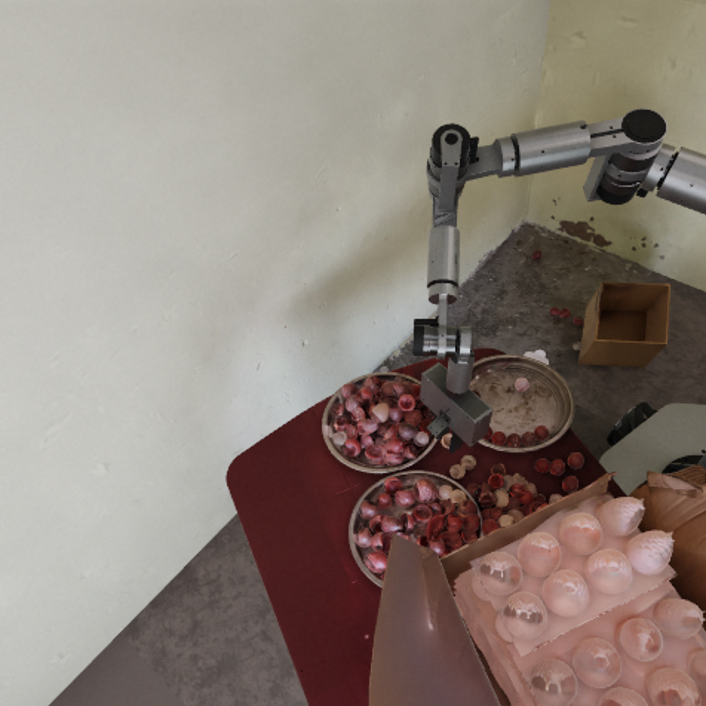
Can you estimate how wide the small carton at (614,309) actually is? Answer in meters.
0.3 m
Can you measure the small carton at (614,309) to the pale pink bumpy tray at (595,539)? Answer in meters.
1.7 m
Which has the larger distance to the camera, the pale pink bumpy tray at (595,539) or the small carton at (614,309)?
the small carton
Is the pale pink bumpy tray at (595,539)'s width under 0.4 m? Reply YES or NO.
YES
